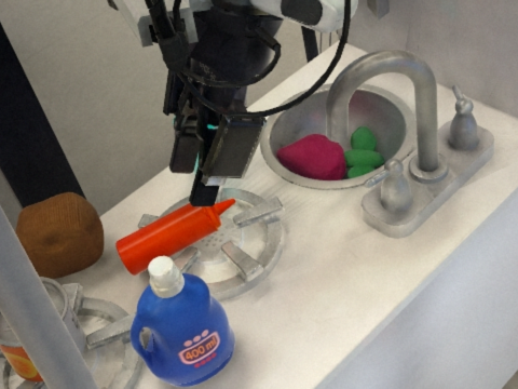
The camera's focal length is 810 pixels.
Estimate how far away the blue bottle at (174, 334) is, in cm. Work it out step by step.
Actual span ≈ 7.4 cm
Endpoints: (142, 358), (220, 302)
Span in the image = √((220 - 142)² + (358 - 302)²) = 96 px
Depth = focal length × actual span / span in the image = 810 × 7.4 / 96 = 62.4 cm
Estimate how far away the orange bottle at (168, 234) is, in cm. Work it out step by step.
Actual span ≈ 11.3 cm
Endpoints: (122, 260), (234, 199)
Span in the image = √((234 - 122)² + (260 - 199)²) = 128 px
Depth = focal length × actual span / span in the image = 810 × 11.3 / 128 = 71.5 cm
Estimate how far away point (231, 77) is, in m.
0.627
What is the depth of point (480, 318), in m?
0.875
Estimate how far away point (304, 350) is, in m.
0.675
